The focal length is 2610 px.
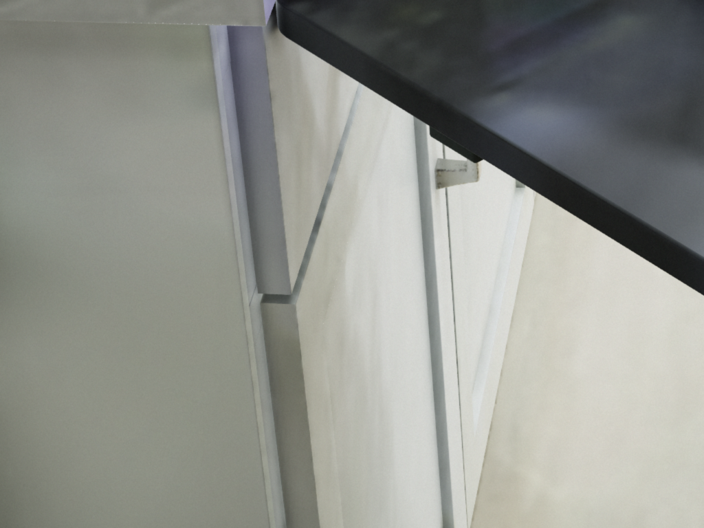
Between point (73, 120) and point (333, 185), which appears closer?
point (73, 120)

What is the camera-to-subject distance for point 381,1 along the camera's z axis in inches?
49.48

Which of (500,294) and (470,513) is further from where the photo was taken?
(500,294)

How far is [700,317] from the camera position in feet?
8.108

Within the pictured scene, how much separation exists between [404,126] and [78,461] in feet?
1.369

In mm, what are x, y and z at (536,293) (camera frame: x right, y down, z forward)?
(179, 28, 2522)

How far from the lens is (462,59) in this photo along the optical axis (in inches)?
47.61

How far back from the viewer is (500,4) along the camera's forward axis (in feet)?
4.096

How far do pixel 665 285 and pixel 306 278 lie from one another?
1195mm

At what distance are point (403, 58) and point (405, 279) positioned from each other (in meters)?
0.537

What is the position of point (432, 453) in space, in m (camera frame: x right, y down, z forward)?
(0.058, 0.137, 1.886)

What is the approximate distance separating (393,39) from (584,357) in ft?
4.061

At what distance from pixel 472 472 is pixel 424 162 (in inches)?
14.57

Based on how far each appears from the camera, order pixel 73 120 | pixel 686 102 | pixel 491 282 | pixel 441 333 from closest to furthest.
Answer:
pixel 686 102, pixel 73 120, pixel 441 333, pixel 491 282

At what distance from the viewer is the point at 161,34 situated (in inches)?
48.00

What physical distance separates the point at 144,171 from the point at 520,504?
1066mm

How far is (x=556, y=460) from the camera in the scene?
2316mm

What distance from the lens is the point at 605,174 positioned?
1.126m

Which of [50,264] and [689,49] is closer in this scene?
[689,49]

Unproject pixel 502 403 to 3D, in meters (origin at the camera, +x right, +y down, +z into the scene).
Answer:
(0.138, 0.128, 2.387)

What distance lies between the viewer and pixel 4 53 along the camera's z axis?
4.072 ft

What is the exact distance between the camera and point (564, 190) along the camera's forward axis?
3.712 ft

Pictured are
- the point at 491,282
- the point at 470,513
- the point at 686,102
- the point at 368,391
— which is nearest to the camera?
the point at 686,102
